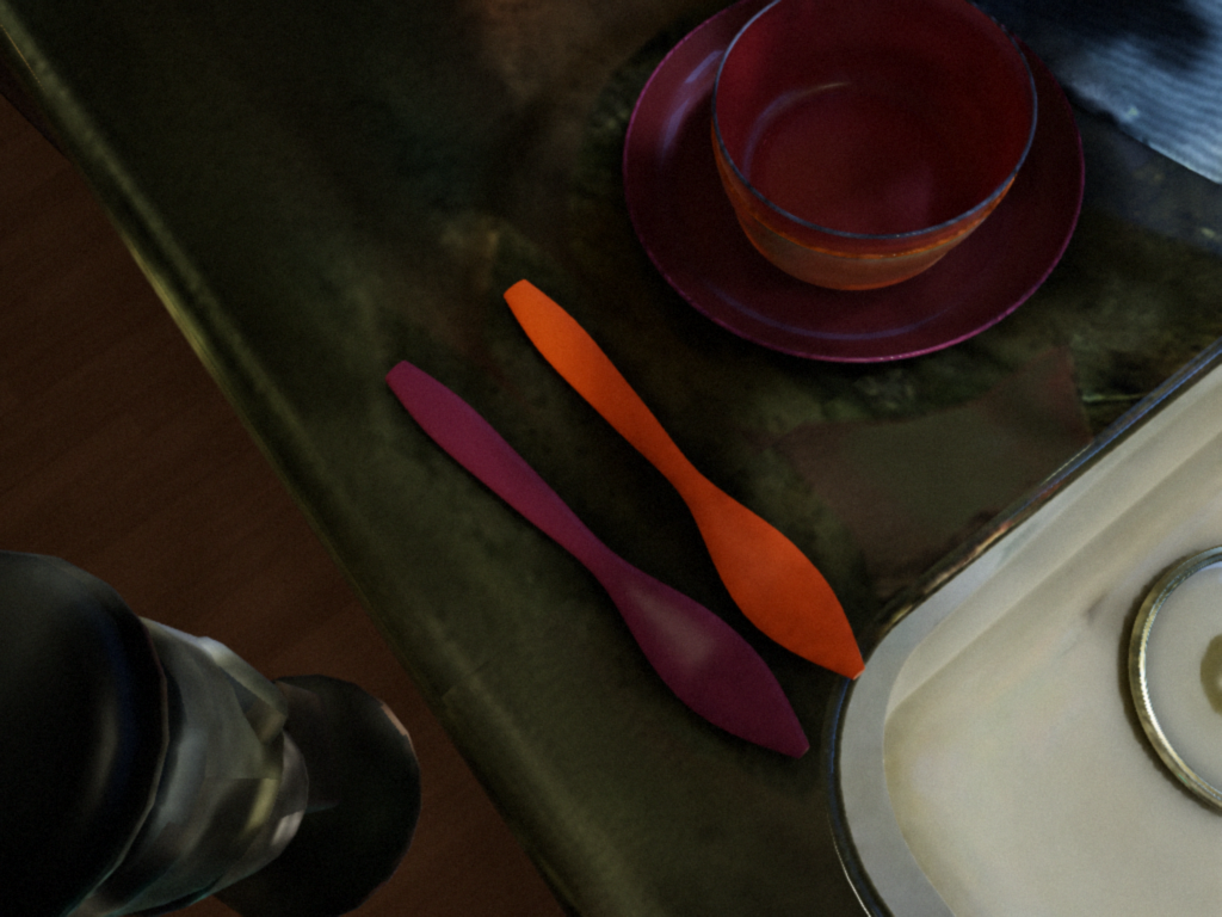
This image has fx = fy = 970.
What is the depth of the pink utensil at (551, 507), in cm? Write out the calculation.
Physical size ≈ 22.0 cm
Edge pixels: (404, 360), (800, 757)
Apparent size = √((800 − 404)² + (757 − 360)²) = 561 px
Distance = focal length × physical size ÷ apparent size = 970 × 22.0 ÷ 561 = 38.0 cm
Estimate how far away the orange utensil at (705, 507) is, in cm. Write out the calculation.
Physical size ≈ 21.0 cm
Edge pixels: (508, 289), (857, 676)
Apparent size = √((857 − 508)² + (676 − 289)²) = 521 px
Distance = focal length × physical size ÷ apparent size = 970 × 21.0 ÷ 521 = 39.1 cm
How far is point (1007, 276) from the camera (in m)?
0.400
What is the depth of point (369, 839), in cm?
19.0
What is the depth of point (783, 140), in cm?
41.6
